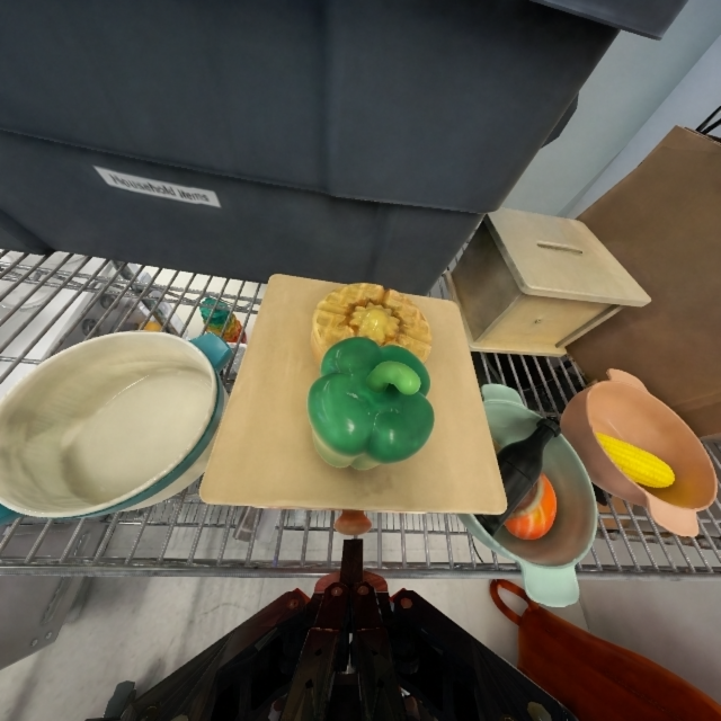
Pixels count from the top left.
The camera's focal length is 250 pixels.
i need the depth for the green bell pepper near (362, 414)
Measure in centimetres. 7.8 centimetres
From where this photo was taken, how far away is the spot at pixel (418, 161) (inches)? 6.7 inches
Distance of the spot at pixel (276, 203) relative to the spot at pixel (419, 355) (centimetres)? 17.6 centimetres
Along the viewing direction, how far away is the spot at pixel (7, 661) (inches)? 18.1 inches
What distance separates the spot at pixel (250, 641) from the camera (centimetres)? 8.9 centimetres
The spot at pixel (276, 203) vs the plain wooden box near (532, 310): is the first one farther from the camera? no
